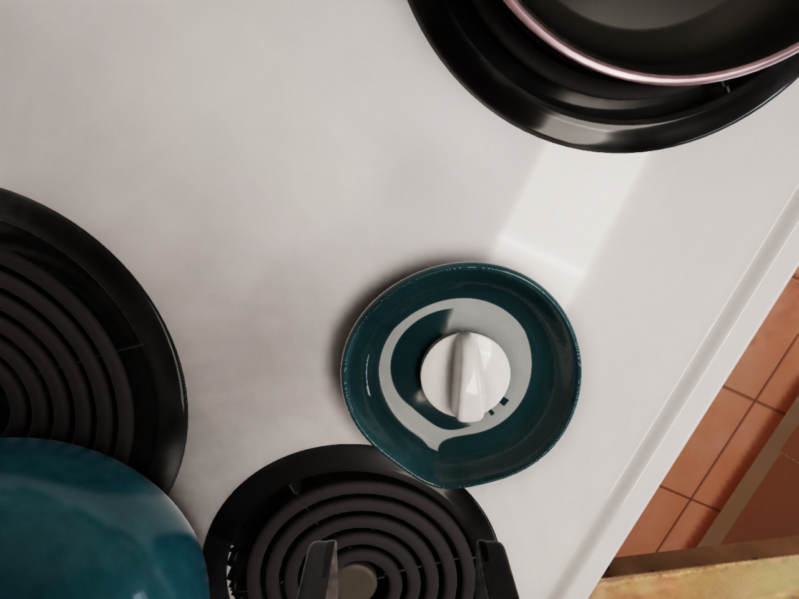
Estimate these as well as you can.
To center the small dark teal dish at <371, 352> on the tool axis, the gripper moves 1.8 centimetres left and 0.0 centimetres up.
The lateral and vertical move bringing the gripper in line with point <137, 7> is 13.1 centimetres left and 17.5 centimetres up.
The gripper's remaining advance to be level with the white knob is 12.4 centimetres.
